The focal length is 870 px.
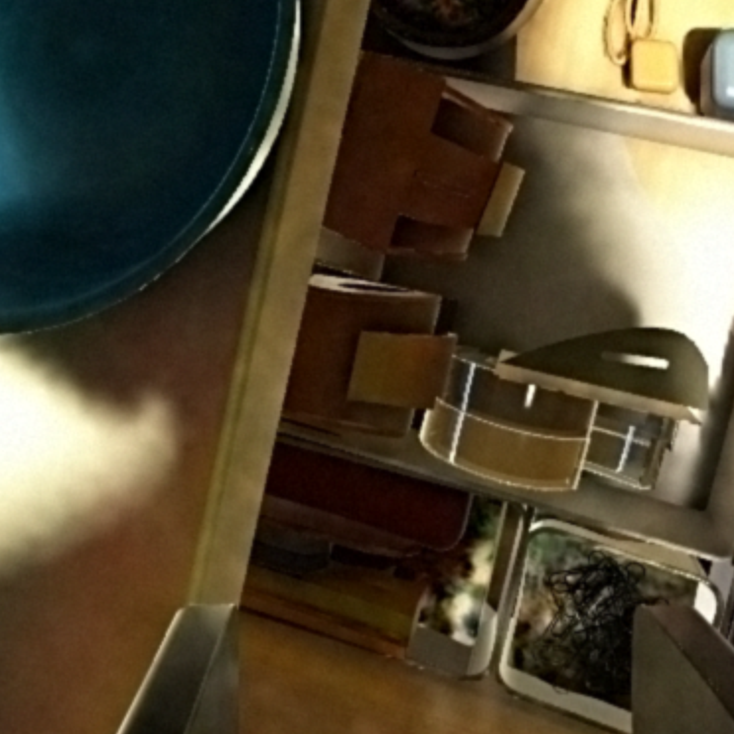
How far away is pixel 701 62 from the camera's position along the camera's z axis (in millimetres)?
342

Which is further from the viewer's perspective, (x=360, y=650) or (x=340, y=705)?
(x=360, y=650)

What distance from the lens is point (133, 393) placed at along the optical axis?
196 mm

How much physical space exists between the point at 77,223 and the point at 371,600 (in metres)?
0.21

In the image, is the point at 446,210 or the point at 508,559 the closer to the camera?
the point at 446,210

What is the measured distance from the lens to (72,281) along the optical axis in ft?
0.58

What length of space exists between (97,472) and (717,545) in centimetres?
23.4

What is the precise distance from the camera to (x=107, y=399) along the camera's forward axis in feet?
0.65

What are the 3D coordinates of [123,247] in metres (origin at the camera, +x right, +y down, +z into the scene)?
(-0.051, -0.025, 0.182)

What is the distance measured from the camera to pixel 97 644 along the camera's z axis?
206 millimetres

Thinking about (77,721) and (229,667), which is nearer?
(229,667)

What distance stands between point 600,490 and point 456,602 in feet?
0.25

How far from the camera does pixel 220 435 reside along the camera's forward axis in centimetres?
19.2

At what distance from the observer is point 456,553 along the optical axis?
0.36 metres

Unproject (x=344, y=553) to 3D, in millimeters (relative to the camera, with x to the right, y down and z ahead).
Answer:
(-9, 75, 359)

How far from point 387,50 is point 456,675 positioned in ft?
0.85

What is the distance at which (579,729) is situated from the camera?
33.7 centimetres
